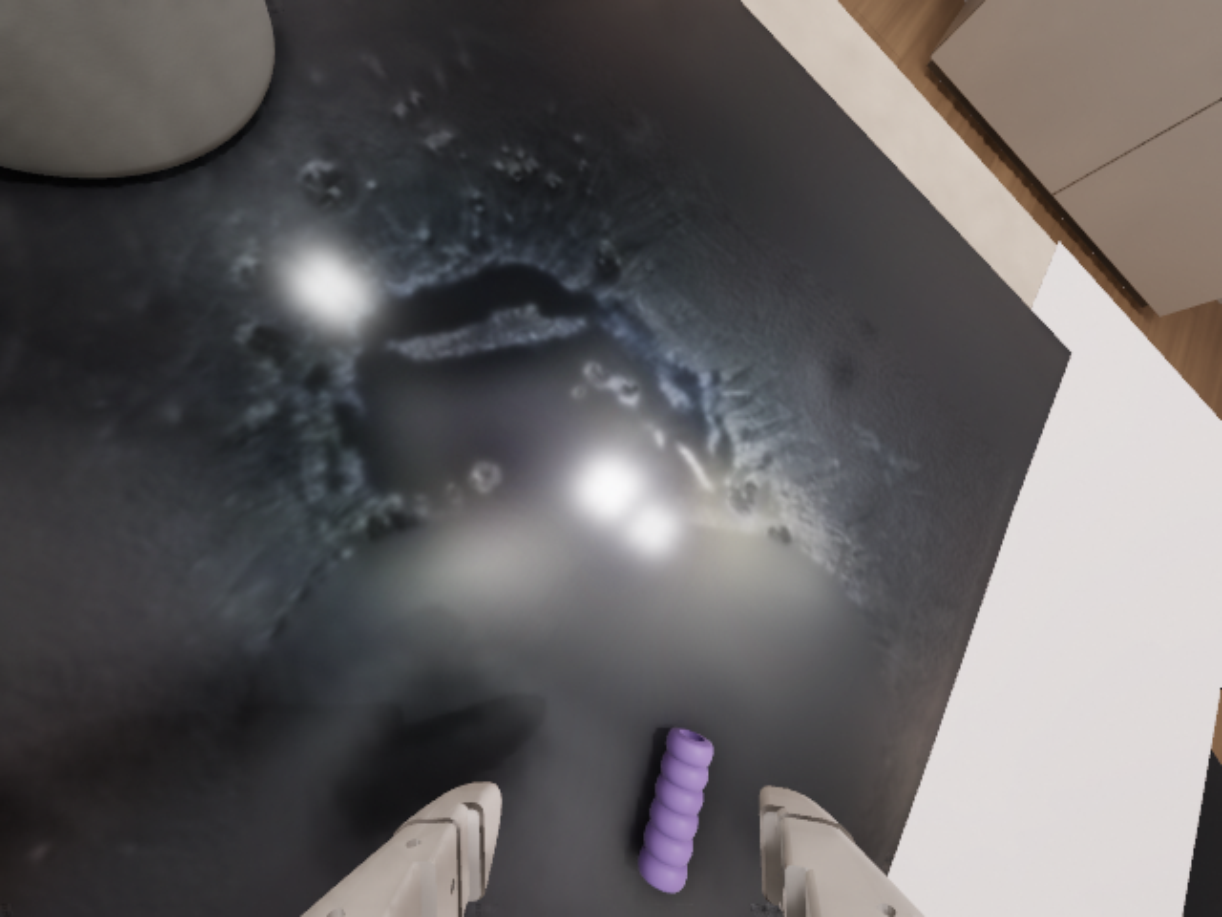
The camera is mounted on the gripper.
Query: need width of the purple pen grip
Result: 0.5 in
